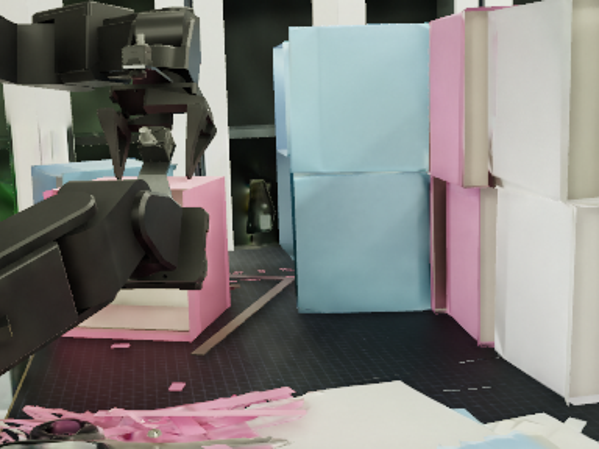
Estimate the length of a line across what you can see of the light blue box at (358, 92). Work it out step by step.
Actual span: about 15.6 cm
Edges: (358, 24), (360, 171)
Span in pixels = sqrt((360 - 358)^2 + (171 - 24)^2) = 147 px
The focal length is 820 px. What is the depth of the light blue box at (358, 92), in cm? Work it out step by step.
Distance from the camera = focal length * actual span / span in pixels = 820 * 15.6 / 147 = 87.0 cm
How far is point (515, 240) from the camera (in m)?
0.712
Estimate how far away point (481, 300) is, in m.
0.783
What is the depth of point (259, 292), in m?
1.032
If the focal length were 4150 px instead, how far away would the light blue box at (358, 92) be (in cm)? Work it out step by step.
Distance from the camera = focal length * actual span / span in pixels = 4150 * 15.6 / 147 = 440.4 cm
